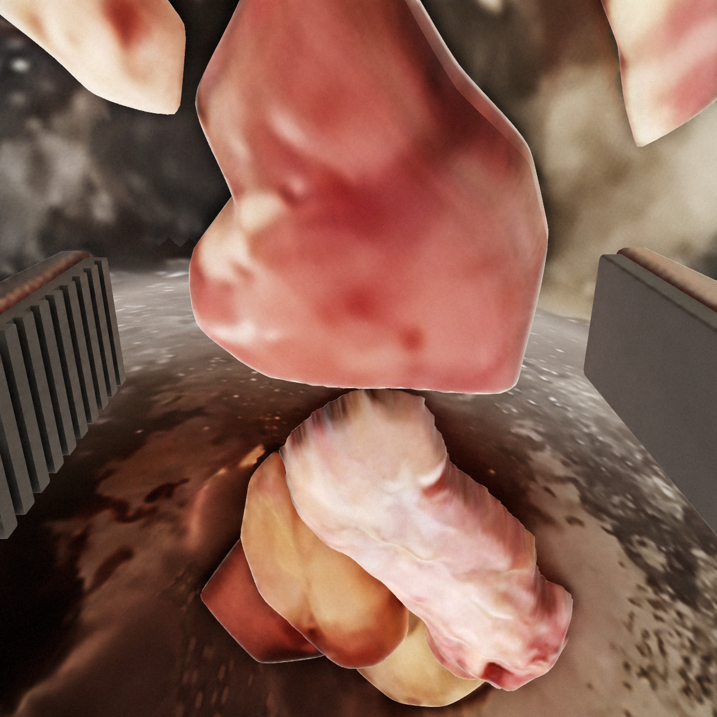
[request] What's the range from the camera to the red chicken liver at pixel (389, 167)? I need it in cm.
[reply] about 10.3cm
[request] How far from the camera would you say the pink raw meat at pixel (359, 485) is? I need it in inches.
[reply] about 11.8in
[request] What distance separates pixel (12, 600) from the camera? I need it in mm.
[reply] about 330mm
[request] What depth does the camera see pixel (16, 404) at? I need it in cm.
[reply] about 7.1cm
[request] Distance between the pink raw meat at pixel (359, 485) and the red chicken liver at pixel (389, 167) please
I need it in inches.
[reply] about 8.5in
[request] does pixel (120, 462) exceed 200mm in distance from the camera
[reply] yes
